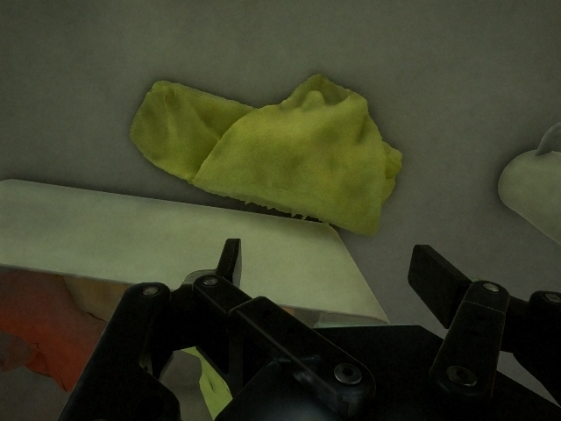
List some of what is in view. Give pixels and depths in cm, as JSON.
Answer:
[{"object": "yellow cloth", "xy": [352, 164], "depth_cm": 28.4}]

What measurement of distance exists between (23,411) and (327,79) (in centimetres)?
50.8

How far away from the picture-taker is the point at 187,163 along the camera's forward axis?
1.031 ft

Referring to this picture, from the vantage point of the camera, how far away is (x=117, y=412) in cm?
6.4

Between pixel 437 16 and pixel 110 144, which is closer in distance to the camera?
pixel 437 16

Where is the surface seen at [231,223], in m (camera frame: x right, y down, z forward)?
(-0.045, 0.012, 0.306)

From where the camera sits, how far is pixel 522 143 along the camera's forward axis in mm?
326

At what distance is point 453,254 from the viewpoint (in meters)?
0.372

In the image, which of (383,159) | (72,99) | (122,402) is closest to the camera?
(122,402)

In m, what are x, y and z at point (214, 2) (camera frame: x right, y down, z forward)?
(-0.056, -0.177, 0.279)

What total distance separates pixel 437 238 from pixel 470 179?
7.1 centimetres

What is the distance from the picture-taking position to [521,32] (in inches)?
11.39

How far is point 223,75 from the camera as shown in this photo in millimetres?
300

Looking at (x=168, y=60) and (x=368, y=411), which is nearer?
(x=368, y=411)

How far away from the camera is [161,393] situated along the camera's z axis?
0.069m

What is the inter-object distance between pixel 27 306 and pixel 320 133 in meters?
0.311

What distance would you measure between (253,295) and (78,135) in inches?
9.73

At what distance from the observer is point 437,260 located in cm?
13.9
